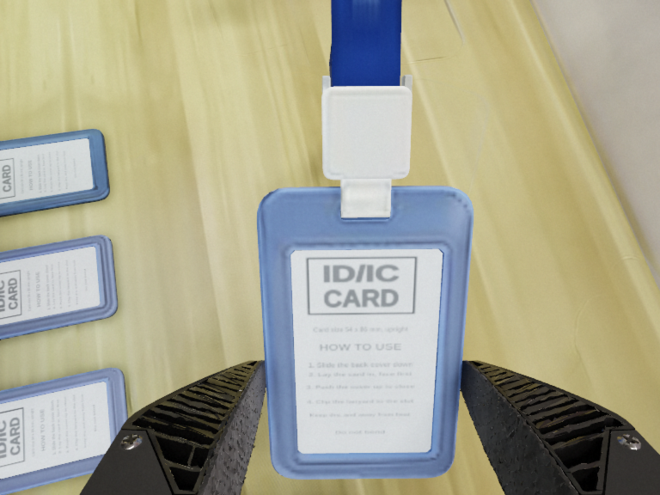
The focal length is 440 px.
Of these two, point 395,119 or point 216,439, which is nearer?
point 216,439

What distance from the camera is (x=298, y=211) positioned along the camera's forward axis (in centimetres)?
13.7

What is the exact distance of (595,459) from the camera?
4.18 inches

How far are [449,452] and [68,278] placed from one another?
0.312m

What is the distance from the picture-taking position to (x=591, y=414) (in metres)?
0.115

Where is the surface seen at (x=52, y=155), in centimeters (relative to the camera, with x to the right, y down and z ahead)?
(-23.5, -7.8, 37.2)

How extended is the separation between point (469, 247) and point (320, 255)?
4.8 centimetres

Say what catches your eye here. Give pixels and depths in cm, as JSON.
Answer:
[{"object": "blue badge holder", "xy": [339, 347], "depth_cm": 15.1}, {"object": "white clip", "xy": [355, 127], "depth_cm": 12.8}]

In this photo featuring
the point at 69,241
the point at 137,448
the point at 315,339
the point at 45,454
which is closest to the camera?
the point at 137,448

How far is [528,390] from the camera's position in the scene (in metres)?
0.127

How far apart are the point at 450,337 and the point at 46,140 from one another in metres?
0.382

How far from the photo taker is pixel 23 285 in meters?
0.338

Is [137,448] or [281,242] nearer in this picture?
[137,448]

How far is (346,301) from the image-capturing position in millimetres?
146

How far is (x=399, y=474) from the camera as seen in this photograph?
0.541ft

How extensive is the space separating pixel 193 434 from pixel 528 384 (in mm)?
95

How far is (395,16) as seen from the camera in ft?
0.410

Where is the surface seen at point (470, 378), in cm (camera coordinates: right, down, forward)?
(4.7, 4.4, 14.6)
